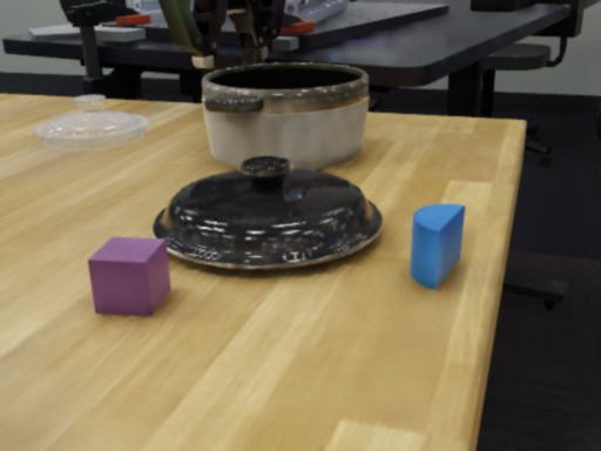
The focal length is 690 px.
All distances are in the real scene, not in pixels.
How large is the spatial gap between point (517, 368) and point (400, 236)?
4.302 ft

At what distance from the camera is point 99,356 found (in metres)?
0.265

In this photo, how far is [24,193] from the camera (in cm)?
45.2

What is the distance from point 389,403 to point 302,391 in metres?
0.030

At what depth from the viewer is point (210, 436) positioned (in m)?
0.219

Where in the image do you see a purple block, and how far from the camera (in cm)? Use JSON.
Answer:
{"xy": [139, 275], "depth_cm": 28.5}

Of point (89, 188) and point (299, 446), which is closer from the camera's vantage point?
point (299, 446)

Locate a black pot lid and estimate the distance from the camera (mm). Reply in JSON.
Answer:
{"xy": [335, 223], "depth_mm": 338}

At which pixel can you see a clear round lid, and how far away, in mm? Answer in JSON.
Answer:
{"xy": [86, 138], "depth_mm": 539}

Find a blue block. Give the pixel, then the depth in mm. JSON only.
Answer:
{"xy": [432, 262], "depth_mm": 305}

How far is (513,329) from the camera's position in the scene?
1.725m

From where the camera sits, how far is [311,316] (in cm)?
29.0

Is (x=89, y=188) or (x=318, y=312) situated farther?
(x=89, y=188)

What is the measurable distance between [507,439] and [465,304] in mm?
1155

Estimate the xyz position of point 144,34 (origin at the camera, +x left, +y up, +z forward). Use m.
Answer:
(0.191, 0.234, 0.849)

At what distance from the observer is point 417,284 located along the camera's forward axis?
1.036 feet

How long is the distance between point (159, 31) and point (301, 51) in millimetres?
194

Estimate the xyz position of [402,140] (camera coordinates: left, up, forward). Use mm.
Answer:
(-82, 69, 558)

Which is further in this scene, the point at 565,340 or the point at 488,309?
the point at 565,340

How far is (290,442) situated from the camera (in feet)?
0.708

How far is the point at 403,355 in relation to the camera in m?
0.261
